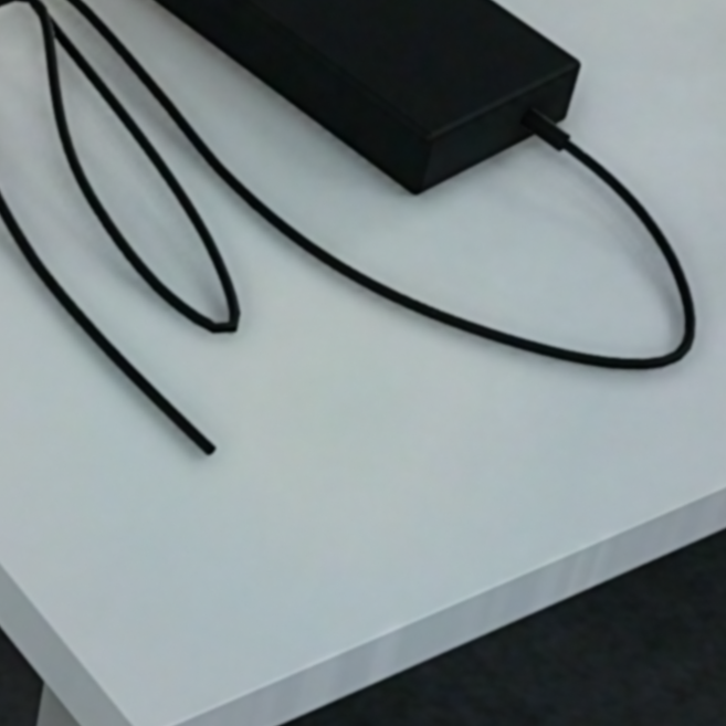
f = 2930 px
Which is closer to where the photo was taken from, the surface at (439, 714) or the surface at (132, 264)? -> the surface at (132, 264)
Please give distance of the surface at (439, 714) from the surface at (470, 98). -> 890mm
camera to the surface at (198, 435) distance pls -> 974mm
What is the distance between the camera and the surface at (470, 98)? -> 1101mm
Distance between the surface at (195, 241) and the surface at (561, 397) please -> 145mm
